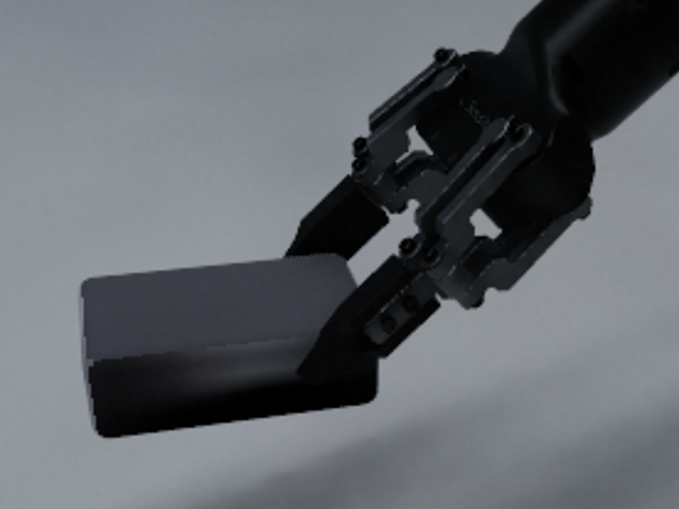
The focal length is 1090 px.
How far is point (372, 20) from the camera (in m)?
1.05
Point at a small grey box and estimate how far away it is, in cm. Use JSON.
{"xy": [264, 313], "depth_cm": 37.6}
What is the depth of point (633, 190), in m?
0.74
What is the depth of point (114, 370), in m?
0.35
